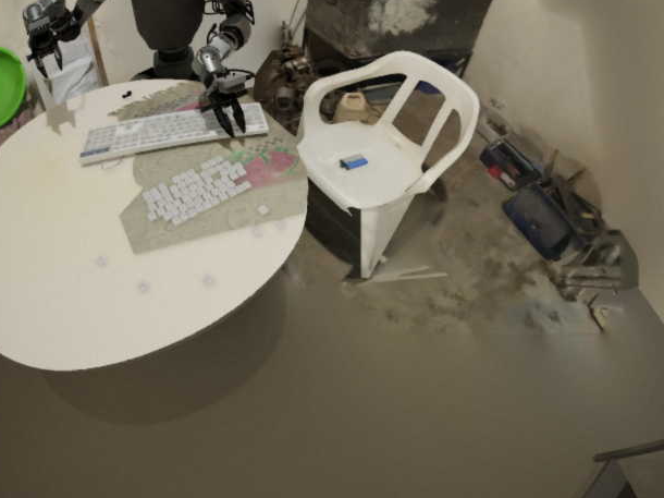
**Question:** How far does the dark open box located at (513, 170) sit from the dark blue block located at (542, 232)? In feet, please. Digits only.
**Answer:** 1.4

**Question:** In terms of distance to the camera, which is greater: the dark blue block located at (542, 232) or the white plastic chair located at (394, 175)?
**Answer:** dark blue block

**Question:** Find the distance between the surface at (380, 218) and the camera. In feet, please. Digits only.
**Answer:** 3.9

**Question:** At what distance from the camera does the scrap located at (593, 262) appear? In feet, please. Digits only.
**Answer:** 5.4

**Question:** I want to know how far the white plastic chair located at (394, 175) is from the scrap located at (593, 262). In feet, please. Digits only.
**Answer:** 4.4

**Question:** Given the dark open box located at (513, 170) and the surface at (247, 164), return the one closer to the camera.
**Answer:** surface at (247, 164)

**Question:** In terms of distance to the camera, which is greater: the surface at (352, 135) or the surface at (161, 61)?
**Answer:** surface at (352, 135)

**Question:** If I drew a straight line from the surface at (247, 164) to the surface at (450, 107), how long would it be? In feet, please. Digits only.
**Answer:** 2.8

